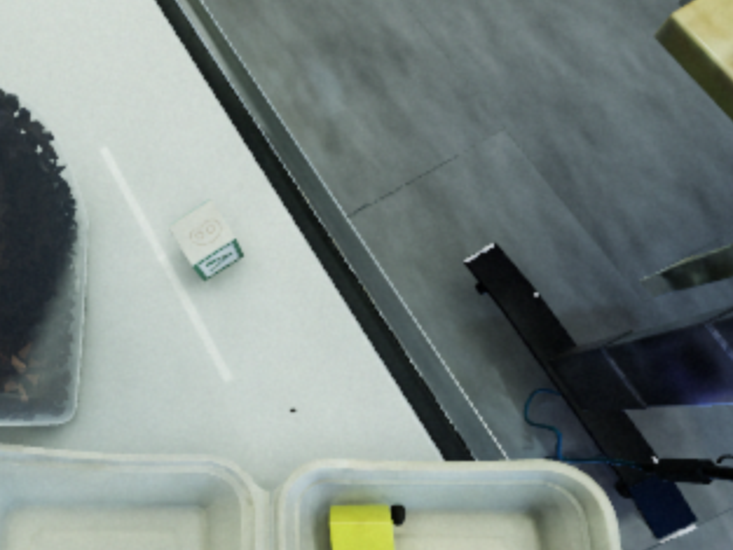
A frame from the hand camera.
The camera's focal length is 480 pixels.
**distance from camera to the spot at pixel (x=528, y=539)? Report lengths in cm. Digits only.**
24.7

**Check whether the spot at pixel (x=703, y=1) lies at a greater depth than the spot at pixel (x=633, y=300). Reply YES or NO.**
NO

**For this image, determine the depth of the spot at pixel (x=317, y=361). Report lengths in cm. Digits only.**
27.6

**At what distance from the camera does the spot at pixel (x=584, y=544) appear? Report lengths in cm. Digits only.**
22.6

